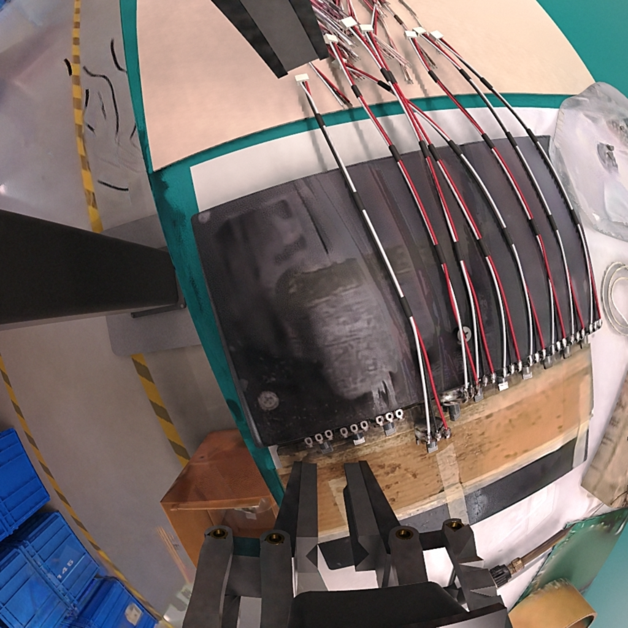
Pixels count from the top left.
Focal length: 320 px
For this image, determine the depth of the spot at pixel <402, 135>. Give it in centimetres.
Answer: The spot at pixel <402, 135> appears at a camera distance of 16.3 centimeters.
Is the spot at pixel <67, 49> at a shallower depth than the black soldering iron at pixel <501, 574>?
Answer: no
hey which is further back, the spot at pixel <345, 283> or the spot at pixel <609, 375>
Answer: Of the spot at pixel <345, 283> and the spot at pixel <609, 375>, the one farther from the camera is the spot at pixel <609, 375>.
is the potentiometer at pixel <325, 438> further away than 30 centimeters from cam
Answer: no
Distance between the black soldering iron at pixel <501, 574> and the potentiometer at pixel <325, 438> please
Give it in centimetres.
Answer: Going straight from the black soldering iron at pixel <501, 574> to the potentiometer at pixel <325, 438> covers 20.5 centimeters.
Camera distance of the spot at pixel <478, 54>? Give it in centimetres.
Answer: The z-distance from the camera to the spot at pixel <478, 54> is 15.5 centimeters.
